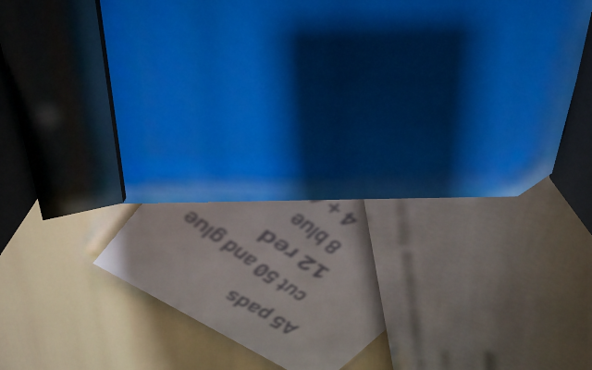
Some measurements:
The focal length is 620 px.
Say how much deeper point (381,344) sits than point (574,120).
15.6 centimetres
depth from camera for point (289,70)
9.0 centimetres
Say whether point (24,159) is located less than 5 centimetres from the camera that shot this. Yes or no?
no
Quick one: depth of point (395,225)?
20.9 centimetres
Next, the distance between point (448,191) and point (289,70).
3.3 centimetres
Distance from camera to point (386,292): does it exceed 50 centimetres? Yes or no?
no
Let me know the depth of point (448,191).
10.0 centimetres
